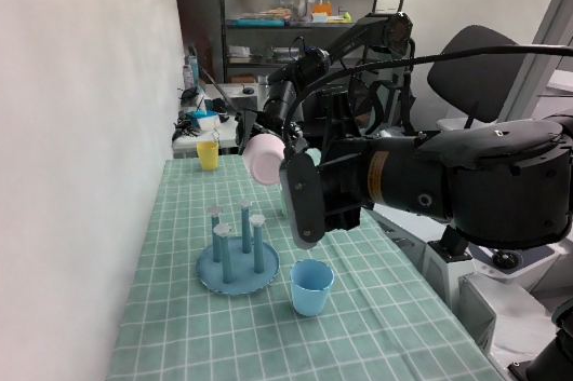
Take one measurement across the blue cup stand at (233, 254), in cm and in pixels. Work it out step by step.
Actual span: about 18.5 cm
Edge pixels: (218, 206), (247, 294)
Apparent span = sqrt((247 - 218)^2 + (294 - 206)^2) = 93 px
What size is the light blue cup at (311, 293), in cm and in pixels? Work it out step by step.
Actual span: about 10.1 cm
Edge pixels: (311, 259), (311, 315)
Apparent span = 315 - 259 = 56 px
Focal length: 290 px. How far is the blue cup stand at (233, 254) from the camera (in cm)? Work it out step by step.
Distance from the camera = focal length * actual span / apparent span = 290 * 18.5 / 93 = 57.7 cm
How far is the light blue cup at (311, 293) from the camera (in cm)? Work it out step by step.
Distance from the camera = focal length * actual span / apparent span = 290 * 10.1 / 56 = 52.3 cm
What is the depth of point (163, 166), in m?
1.054
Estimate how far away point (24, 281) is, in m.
0.288
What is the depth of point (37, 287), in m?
0.306
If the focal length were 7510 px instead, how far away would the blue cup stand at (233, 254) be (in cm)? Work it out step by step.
Distance from the camera = focal length * actual span / apparent span = 7510 * 18.5 / 93 = 1493.9 cm
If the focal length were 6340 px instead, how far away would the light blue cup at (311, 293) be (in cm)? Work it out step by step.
Distance from the camera = focal length * actual span / apparent span = 6340 * 10.1 / 56 = 1143.5 cm
